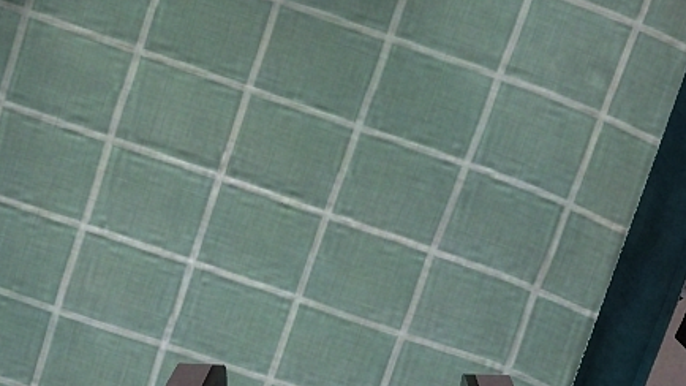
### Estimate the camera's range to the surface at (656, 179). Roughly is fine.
About 43cm.

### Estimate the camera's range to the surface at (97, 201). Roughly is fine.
About 43cm.

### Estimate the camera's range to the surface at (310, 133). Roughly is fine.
About 43cm.

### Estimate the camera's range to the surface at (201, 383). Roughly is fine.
About 14cm.

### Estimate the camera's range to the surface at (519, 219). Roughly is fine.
About 43cm.

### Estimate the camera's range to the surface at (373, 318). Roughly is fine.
About 44cm.

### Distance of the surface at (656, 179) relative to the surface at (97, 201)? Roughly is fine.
About 23cm.

